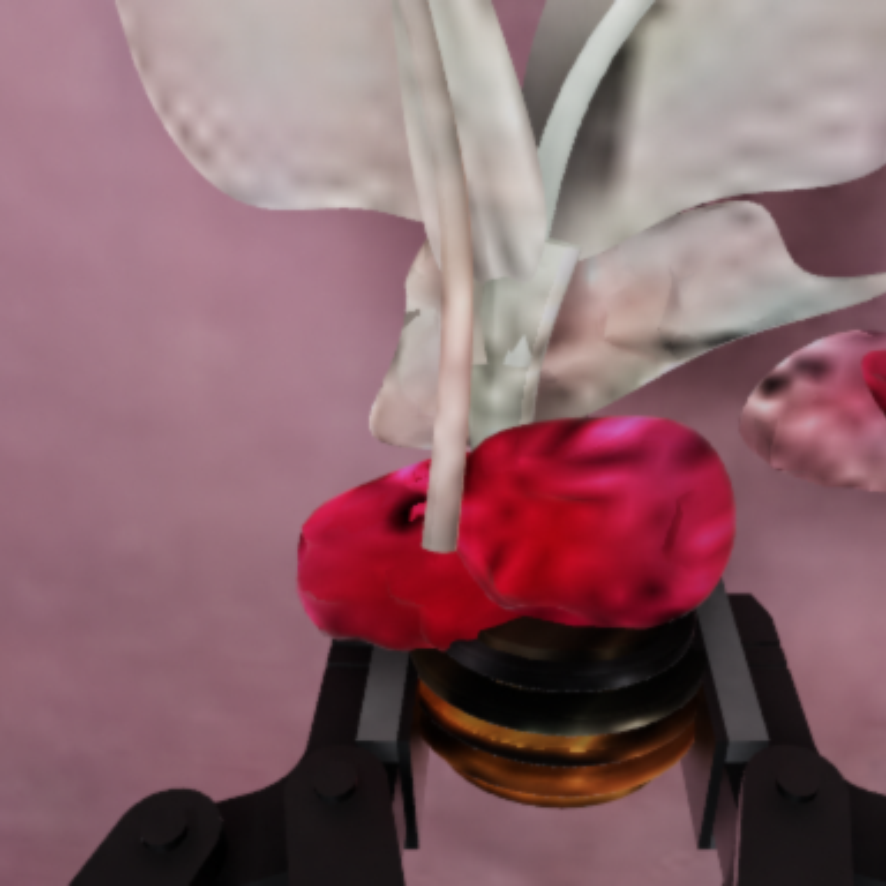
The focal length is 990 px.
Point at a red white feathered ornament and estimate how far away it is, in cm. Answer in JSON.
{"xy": [568, 559], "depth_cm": 11.9}
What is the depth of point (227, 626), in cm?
23.3
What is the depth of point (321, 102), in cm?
11.9
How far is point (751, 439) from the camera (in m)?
0.142
